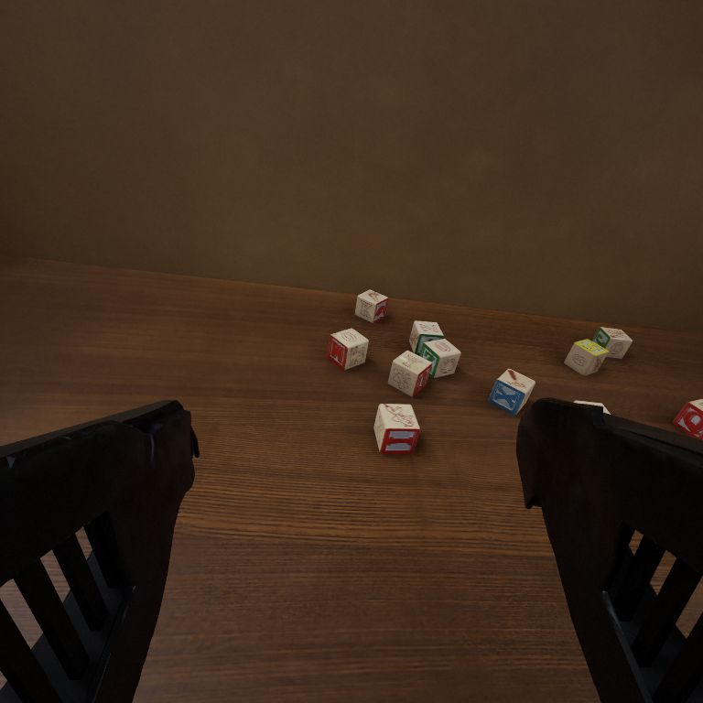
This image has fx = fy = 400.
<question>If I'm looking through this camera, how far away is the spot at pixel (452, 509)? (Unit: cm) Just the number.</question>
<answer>30</answer>
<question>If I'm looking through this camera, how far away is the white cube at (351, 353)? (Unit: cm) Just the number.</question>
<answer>42</answer>
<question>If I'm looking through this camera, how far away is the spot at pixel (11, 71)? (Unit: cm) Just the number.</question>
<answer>44</answer>
